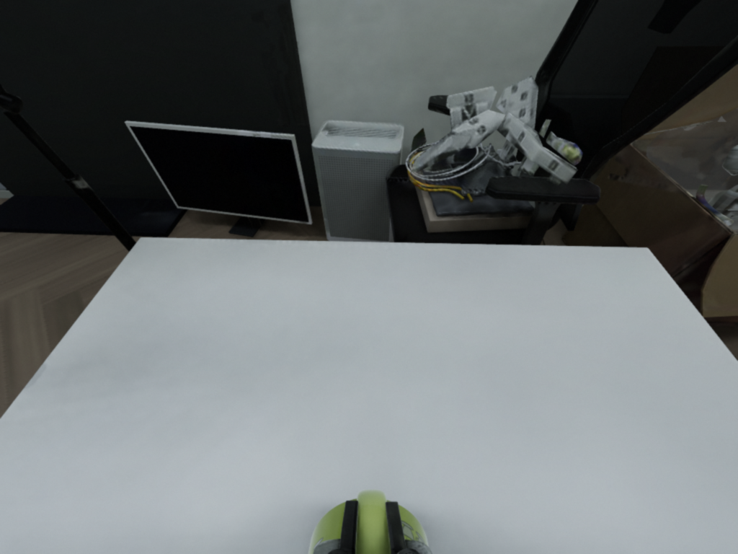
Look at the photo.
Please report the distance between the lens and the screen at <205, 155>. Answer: 123.0 centimeters
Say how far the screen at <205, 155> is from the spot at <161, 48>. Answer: 43.6 centimeters
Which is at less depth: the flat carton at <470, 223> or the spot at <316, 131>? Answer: the flat carton at <470, 223>
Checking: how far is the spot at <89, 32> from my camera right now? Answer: 115.4 centimeters
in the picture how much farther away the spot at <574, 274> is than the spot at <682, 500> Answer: 16.4 centimeters
